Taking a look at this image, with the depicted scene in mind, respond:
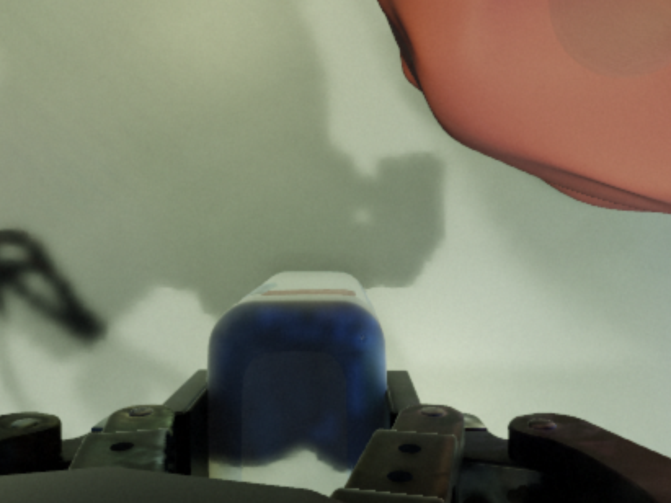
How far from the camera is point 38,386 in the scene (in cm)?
23.0

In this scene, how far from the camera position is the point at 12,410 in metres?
0.23

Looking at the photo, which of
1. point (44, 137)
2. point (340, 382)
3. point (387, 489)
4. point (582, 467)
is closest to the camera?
point (387, 489)

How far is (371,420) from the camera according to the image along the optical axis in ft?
0.43

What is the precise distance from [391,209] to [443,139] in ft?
0.11

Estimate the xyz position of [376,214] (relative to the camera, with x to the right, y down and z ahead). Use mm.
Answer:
(15, -14, 226)

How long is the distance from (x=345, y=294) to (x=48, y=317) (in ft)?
0.45

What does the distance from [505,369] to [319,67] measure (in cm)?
13.2

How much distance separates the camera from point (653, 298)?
0.23 metres

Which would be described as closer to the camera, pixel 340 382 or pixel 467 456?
pixel 467 456

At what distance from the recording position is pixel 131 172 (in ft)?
0.74

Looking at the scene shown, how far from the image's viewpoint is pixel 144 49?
0.735 feet

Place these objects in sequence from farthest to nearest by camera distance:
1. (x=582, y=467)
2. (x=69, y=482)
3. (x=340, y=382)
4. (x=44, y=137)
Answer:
(x=44, y=137)
(x=340, y=382)
(x=582, y=467)
(x=69, y=482)

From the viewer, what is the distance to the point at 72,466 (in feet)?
0.25

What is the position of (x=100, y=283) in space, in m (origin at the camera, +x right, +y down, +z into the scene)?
(-0.087, 0.012, 0.228)

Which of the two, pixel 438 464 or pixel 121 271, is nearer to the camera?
pixel 438 464

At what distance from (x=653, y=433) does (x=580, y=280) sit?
2.49 inches

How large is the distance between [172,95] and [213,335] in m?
0.12

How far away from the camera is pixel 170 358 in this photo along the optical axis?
23.0cm

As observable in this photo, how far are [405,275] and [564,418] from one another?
12.2 centimetres

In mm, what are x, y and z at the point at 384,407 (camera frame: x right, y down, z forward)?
(11, 34, 135)

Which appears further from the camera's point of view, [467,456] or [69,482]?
[467,456]

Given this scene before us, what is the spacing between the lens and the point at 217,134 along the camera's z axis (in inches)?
8.87
